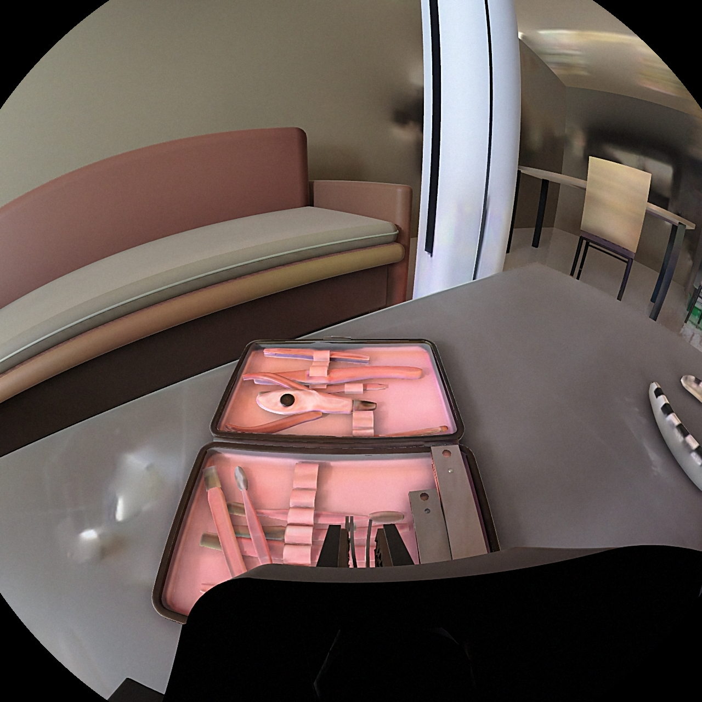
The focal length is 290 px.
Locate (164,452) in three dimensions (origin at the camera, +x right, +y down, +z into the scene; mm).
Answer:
(-117, 64, 151)

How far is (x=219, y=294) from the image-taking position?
25.76 inches

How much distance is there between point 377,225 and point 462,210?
34.4 cm

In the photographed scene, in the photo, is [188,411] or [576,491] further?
[188,411]

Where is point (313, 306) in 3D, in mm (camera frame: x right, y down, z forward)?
(-123, -147, 953)

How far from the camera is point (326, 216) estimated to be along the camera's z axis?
102.4 cm

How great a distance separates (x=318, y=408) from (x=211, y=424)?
6.6 centimetres

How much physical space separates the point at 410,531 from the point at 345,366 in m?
0.128

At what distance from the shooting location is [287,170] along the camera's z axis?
1.158 metres

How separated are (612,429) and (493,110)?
0.652 m

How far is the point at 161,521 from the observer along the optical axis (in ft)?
0.374

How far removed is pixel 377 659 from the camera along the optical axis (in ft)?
0.043

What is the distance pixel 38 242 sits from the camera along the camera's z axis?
63.5 centimetres

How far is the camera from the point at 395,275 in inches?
41.59

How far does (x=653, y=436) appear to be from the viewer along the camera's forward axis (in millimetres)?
138

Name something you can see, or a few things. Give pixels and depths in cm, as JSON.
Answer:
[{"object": "dining chair", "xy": [624, 184], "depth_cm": 90.7}, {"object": "pink cuticle nipper", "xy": [297, 400], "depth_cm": 17.9}]

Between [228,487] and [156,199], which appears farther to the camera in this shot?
[156,199]

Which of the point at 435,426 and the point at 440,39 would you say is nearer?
the point at 435,426
